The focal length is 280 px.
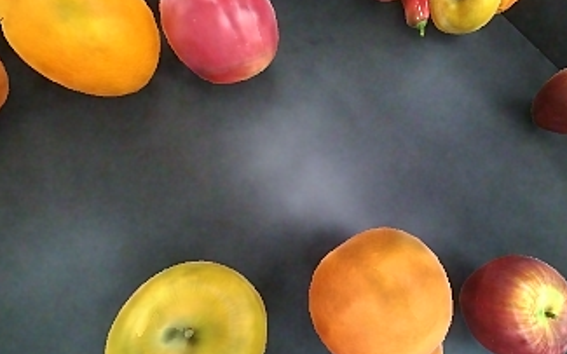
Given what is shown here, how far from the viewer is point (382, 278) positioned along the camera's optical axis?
15.3cm

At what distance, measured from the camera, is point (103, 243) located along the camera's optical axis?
25.1cm

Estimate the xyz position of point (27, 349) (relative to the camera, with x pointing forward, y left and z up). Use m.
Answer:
(0.221, 0.162, -0.116)

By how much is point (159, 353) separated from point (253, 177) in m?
0.156

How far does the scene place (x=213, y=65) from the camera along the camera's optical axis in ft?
0.873

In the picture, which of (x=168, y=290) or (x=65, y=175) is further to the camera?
(x=65, y=175)

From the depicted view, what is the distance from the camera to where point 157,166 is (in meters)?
0.280

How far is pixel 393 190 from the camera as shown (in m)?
0.275

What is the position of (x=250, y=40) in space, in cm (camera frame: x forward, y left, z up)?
(25.3, 2.2, 11.2)

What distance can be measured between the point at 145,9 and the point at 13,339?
0.835ft

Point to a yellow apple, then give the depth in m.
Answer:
(177, 344), 0.159 m

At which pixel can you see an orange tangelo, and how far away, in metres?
(375, 285), 0.152 metres

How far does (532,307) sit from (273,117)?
27.5 centimetres

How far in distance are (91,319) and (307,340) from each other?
6.08 inches

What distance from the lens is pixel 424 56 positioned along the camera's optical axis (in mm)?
360

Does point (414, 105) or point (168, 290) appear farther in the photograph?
point (414, 105)

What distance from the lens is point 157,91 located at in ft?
1.033

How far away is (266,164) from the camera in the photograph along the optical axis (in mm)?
284

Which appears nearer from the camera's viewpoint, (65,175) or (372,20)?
(65,175)
